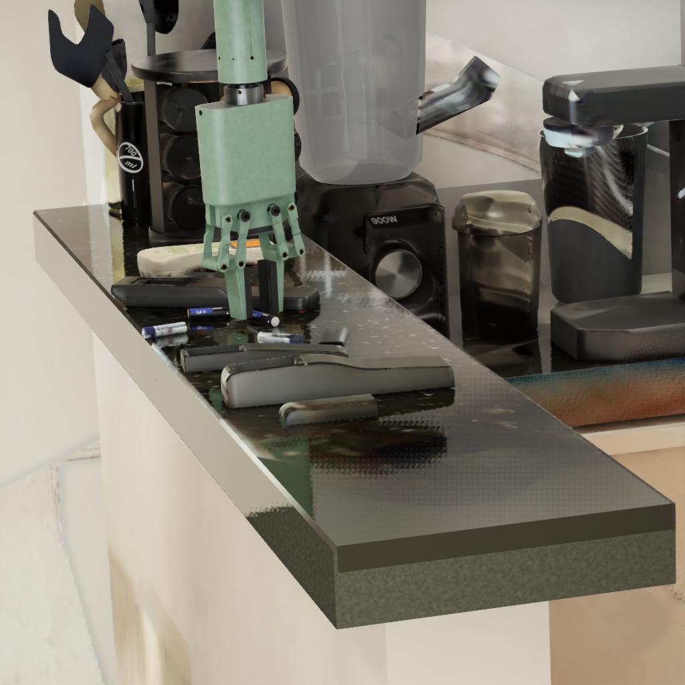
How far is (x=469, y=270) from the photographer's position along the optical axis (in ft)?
10.151

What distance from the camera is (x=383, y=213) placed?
3013 mm

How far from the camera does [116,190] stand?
10.272 feet

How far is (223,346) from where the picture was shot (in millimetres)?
2379

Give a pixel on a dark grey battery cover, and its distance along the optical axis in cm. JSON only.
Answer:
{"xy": [367, 406], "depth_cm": 217.7}

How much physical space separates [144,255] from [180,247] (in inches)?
1.91

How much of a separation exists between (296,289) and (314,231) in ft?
1.379

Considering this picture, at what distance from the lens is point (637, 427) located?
296.9cm

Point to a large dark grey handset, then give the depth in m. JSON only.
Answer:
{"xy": [274, 383], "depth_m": 2.227}

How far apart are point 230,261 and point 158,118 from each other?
15.13 inches

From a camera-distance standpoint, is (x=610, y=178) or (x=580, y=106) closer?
(x=580, y=106)

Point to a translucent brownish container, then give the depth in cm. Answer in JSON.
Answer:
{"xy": [502, 227], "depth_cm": 305.9}

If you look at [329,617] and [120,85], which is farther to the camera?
[120,85]

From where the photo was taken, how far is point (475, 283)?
3.091 metres

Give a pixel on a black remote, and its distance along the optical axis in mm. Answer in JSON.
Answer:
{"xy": [207, 287], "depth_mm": 2594}

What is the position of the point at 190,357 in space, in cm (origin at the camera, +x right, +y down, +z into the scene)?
(-13.6, 1.4, 235.0)

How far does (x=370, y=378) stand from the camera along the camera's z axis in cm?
224.3

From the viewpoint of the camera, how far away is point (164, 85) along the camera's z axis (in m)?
2.864

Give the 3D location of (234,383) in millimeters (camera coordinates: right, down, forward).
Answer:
(-92, 35, 2220)

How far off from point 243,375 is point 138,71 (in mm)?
689

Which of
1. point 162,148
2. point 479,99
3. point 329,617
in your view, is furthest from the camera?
point 479,99
